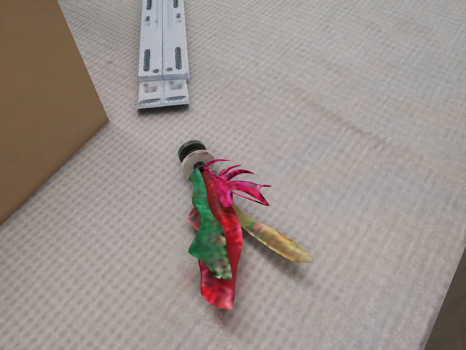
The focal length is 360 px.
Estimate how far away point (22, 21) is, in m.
0.285
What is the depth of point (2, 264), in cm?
31.2
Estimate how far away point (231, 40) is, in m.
0.500
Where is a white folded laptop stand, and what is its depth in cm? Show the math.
Pixel: (168, 90)
Edge pixels: (139, 54), (187, 54)
Size in the image = 187 - 139 = 48 px
Physical size ~ 6.2 cm
Distance from the camera = focal length * physical size / size in the image = 360 * 6.2 / 48 = 46.5 cm
